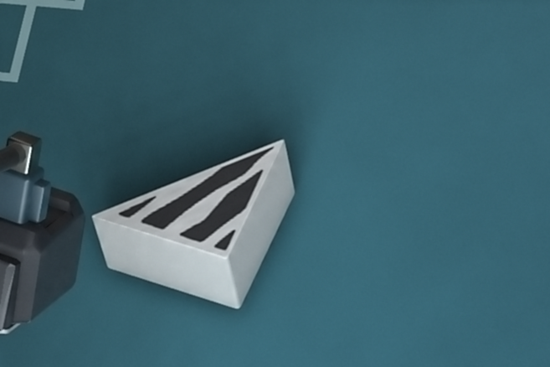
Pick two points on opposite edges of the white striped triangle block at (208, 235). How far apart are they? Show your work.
Actual size: about 4.1 cm
Endpoints: (185, 178), (237, 308)
Size in the image = sqrt((237 - 185)^2 + (308 - 178)^2) = 140 px
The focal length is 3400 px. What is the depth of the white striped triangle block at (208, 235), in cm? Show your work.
Distance from the camera = focal length * actual size / size in the image = 3400 * 4.1 / 140 = 99.6 cm
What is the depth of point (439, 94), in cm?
102.2
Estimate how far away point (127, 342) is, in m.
0.99
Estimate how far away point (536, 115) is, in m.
1.02
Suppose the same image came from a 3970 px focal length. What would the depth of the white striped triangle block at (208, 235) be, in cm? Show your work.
Distance from the camera = focal length * actual size / size in the image = 3970 * 4.1 / 140 = 116.3 cm
